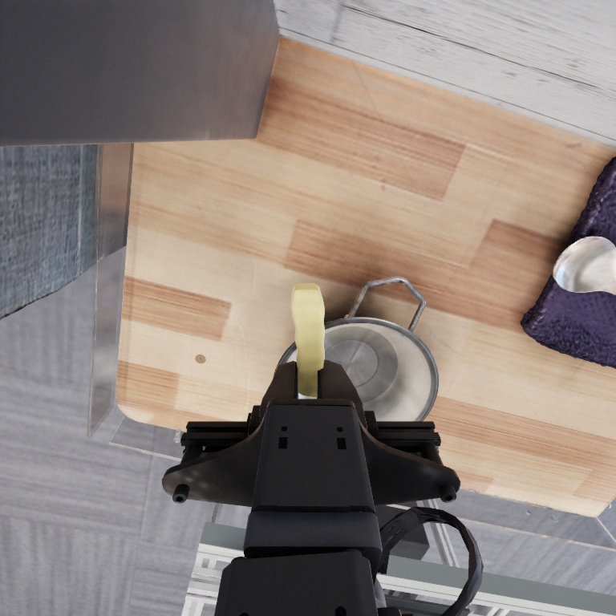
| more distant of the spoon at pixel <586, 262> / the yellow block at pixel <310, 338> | spoon |
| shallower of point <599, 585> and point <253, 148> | point <253, 148> |
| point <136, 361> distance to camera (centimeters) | 24.2 |
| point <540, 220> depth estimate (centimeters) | 20.4 |
